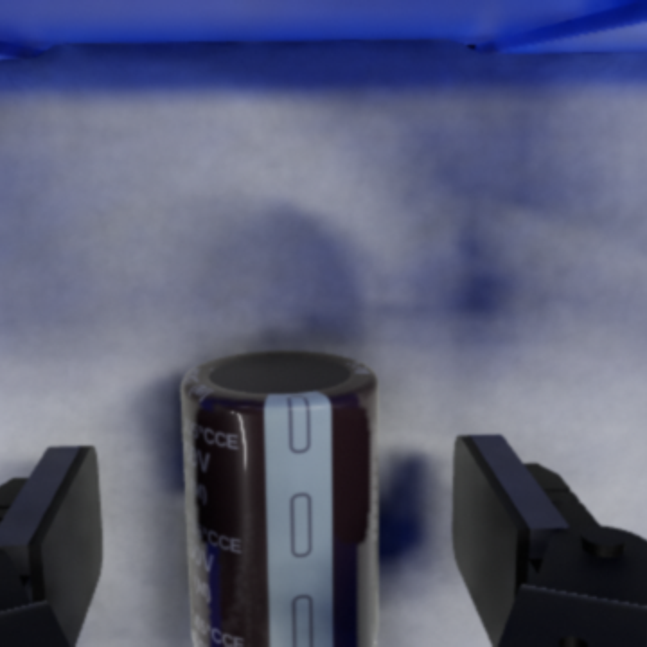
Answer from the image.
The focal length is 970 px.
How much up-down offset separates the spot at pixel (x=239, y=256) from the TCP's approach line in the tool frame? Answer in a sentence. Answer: I'd say 3.7 cm up.
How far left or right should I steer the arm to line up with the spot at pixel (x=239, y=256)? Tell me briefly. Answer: Roughly 0.6 cm left.
